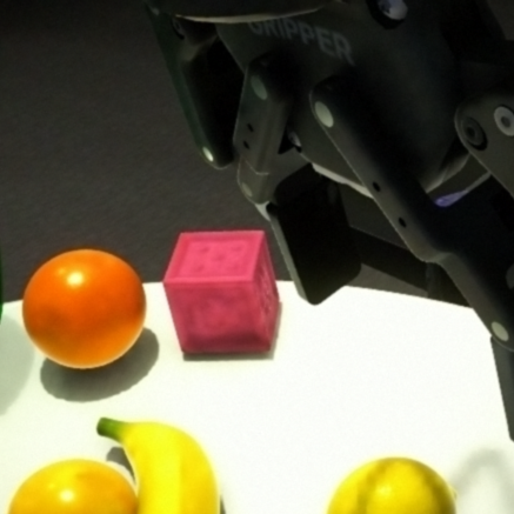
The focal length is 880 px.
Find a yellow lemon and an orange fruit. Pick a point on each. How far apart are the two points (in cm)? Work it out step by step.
Yellow lemon: pixel (371, 511), depth ≈ 38.5 cm
Orange fruit: pixel (59, 315), depth ≈ 50.2 cm
Difference in the image plane ≈ 19.5 cm
Depth difference = 50.2 - 38.5 = 11.7 cm
Distance = √(difference in the image plane² + depth difference²) = √(19.5² + 11.7²) = 22.7 cm
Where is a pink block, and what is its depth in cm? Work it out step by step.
Position in the image: (234, 278)
Edges: (220, 231), (222, 351)
Span in pixels = √((222 - 220)² + (351 - 231)²) = 120 px
Physical span ≈ 7.6 cm
Depth = focal length · physical span / span in pixels = 880 · 7.6 / 120 = 55.7 cm
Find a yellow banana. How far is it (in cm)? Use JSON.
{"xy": [174, 461], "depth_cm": 43.3}
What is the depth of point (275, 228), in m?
0.258
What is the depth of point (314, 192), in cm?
25.7
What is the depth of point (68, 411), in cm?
52.0
